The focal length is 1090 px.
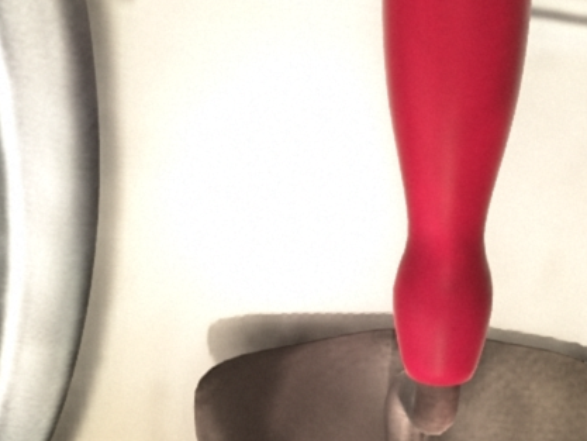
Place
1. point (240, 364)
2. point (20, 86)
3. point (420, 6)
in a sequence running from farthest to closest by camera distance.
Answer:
1. point (240, 364)
2. point (20, 86)
3. point (420, 6)

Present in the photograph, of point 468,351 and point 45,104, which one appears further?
point 45,104

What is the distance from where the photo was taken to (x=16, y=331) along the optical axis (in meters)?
0.21

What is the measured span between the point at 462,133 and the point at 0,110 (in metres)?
0.08

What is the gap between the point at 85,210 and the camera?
200 mm

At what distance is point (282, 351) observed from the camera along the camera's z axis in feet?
0.69

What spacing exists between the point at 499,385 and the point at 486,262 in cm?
5.7

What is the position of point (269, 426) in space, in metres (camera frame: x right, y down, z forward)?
(-0.004, 0.039, 0.212)

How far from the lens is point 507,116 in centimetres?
15.2

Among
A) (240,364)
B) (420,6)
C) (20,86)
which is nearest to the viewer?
(420,6)

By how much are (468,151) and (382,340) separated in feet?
0.22

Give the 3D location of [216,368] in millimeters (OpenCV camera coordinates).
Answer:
(-15, 28, 210)

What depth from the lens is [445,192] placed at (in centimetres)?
15.5

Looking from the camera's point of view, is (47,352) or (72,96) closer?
(72,96)

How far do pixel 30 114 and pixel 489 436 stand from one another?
0.10m

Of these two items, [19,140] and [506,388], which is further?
[506,388]

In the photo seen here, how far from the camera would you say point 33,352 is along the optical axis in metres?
0.22

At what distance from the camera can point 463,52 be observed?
0.477 ft

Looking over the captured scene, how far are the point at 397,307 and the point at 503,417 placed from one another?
0.06m

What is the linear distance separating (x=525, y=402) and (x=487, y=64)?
0.09 metres

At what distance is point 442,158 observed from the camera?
152 mm

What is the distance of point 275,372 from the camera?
0.21 meters

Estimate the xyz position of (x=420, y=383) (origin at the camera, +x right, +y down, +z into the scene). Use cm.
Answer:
(2.0, 2.5, 16.9)
